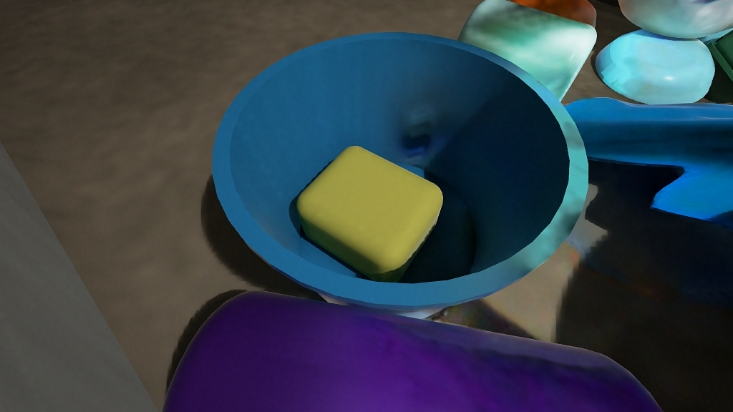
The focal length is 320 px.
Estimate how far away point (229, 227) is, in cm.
25.8
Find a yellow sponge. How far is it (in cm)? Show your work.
Position in the image: (370, 206)
Endpoints: (317, 176), (422, 244)
Apparent span = √((422 - 317)² + (244 - 176)²) = 125 px
Actual span ≈ 8.2 cm
Distance = focal length × actual span / apparent span = 320 × 8.2 / 125 = 21.0 cm
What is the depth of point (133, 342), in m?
0.20
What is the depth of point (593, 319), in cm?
21.6
